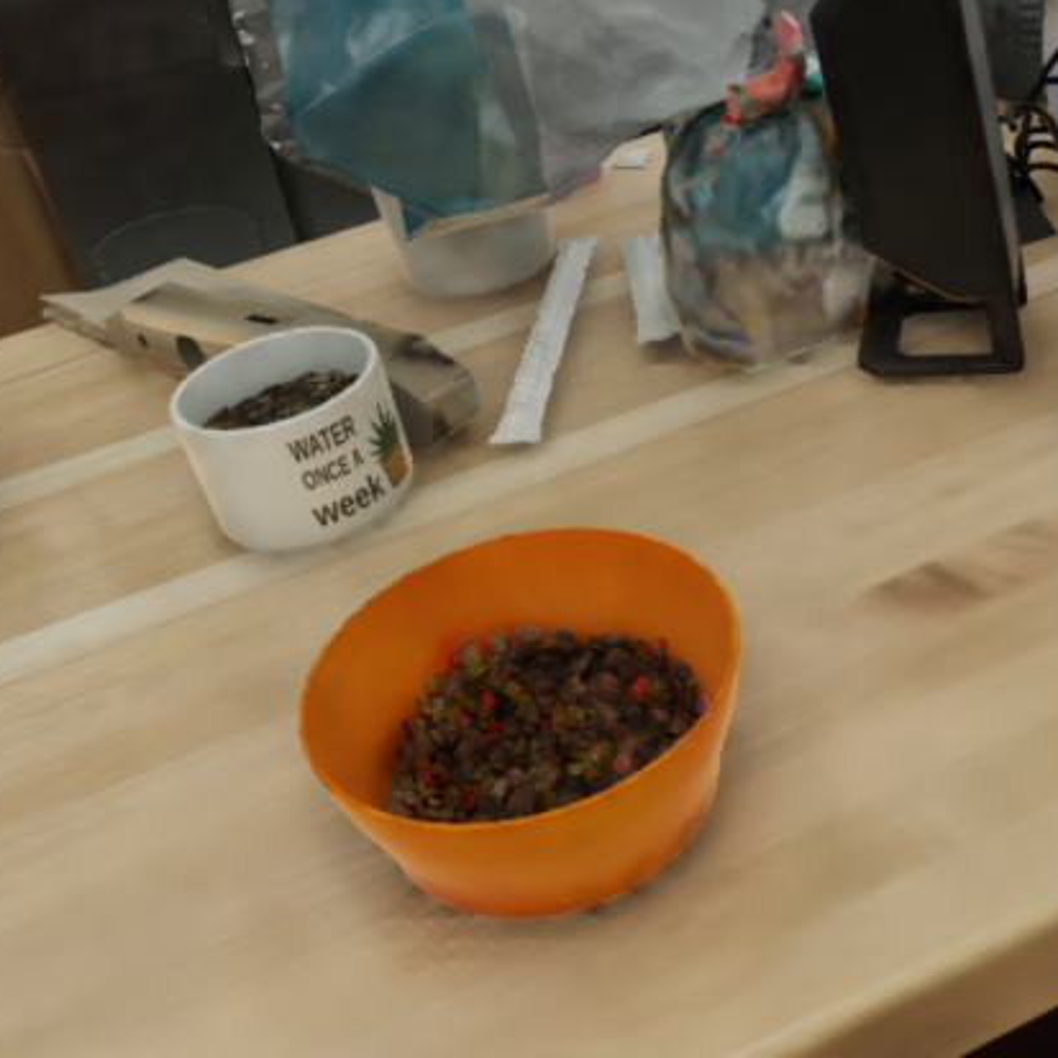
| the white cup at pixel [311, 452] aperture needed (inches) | 3.0 |
